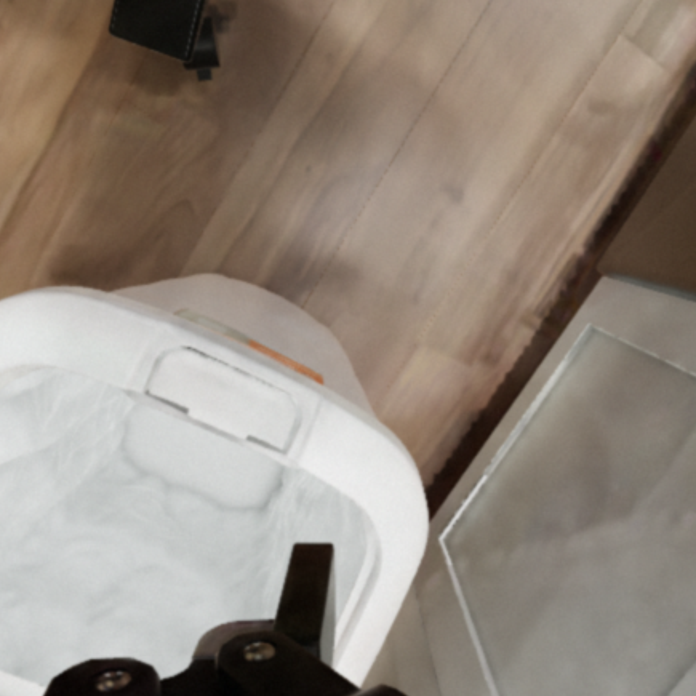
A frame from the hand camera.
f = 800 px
A string stretched from the spot at pixel (522, 202) to the spot at pixel (111, 564) would measure 651 millimeters.
The spot at pixel (48, 448) is at a depth of 719 millimeters.
The picture puts the spot at pixel (237, 376) at a depth of 472 millimeters.
The distance from the camera to the spot at pixel (572, 189) is 1022 millimeters.
